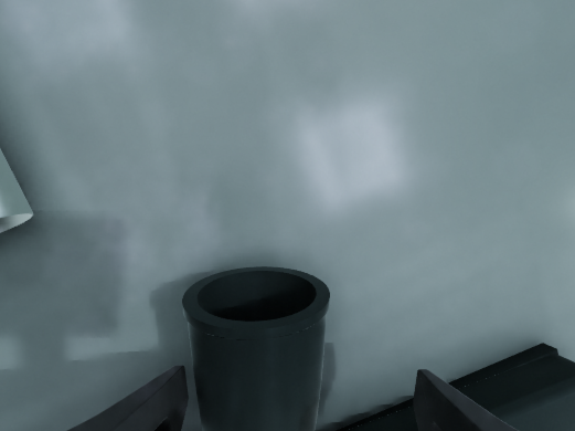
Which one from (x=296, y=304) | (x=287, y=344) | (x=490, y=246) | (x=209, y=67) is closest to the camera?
(x=287, y=344)

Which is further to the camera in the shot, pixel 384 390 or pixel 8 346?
pixel 384 390

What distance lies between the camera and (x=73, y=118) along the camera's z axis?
0.128 metres

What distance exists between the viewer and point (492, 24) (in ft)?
0.508

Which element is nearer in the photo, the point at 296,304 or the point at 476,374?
the point at 296,304

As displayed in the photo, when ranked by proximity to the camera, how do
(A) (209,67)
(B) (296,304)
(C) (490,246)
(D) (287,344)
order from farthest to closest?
1. (C) (490,246)
2. (A) (209,67)
3. (B) (296,304)
4. (D) (287,344)

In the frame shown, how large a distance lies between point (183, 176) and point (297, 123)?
4.8cm

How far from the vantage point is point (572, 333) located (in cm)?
16.6

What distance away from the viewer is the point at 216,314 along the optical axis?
0.353 feet

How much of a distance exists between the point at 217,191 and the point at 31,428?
0.109 metres

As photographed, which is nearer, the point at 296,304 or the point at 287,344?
the point at 287,344

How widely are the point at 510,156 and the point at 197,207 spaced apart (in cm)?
13.9

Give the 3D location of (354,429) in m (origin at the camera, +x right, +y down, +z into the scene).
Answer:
(0.027, 0.086, 0.137)

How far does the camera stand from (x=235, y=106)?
5.40 inches

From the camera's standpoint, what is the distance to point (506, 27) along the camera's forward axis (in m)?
0.156

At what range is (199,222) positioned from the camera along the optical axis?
135mm

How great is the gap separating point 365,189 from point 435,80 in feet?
0.182

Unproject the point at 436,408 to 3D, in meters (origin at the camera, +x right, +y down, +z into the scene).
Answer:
(0.039, 0.050, 0.088)

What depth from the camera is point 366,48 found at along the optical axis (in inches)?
5.73

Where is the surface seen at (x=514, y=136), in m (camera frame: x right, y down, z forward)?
(0.102, -0.035, 0.158)

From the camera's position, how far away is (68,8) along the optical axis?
127 millimetres

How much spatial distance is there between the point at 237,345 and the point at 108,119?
96 millimetres
